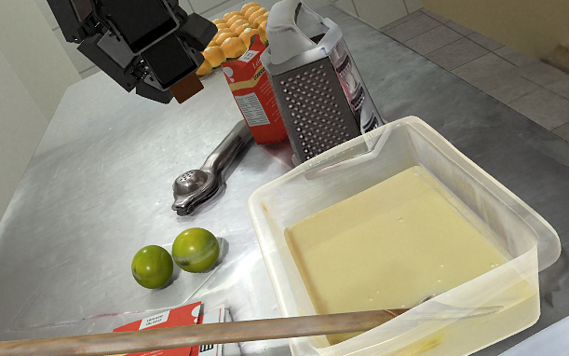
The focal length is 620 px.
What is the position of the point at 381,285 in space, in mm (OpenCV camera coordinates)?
(76, 84, 488)

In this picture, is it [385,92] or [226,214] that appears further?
[385,92]

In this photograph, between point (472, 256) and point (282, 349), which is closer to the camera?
point (472, 256)

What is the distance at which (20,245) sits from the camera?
0.965 meters

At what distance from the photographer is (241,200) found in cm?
78.3

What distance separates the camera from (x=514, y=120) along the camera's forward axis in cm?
67.6

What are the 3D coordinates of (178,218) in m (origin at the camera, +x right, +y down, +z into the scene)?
(-0.140, 0.053, 0.815)

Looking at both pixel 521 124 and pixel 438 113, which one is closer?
pixel 521 124

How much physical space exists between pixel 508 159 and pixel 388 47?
0.449 meters

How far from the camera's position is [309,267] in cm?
54.6

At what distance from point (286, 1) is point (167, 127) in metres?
0.498

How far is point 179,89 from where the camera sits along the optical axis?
0.496 meters

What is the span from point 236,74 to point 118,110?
64.3cm

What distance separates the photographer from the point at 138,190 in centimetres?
95.3

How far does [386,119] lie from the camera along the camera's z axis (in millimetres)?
806

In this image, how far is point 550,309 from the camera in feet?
1.462

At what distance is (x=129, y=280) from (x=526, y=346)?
47.2cm
